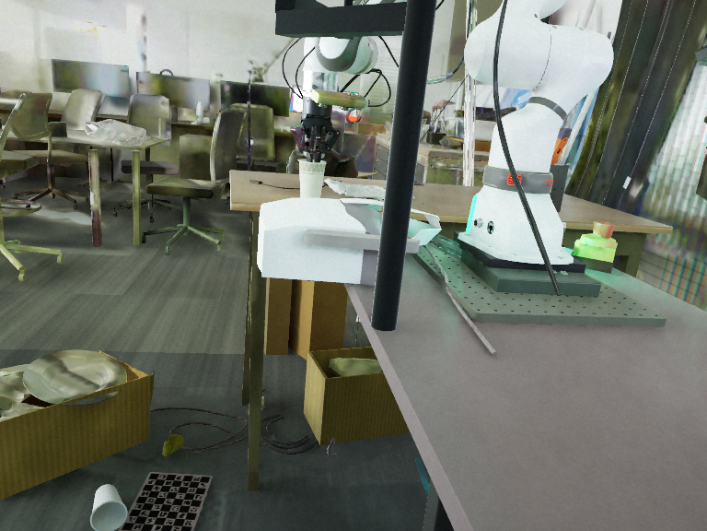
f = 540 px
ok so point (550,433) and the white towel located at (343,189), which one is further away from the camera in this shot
white towel located at (343,189)
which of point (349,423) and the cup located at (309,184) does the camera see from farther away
point (349,423)
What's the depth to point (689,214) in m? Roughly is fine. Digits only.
1.7
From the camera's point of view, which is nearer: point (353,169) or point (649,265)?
point (649,265)
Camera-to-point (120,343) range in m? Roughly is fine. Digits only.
2.4
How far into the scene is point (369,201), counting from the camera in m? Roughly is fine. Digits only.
1.0
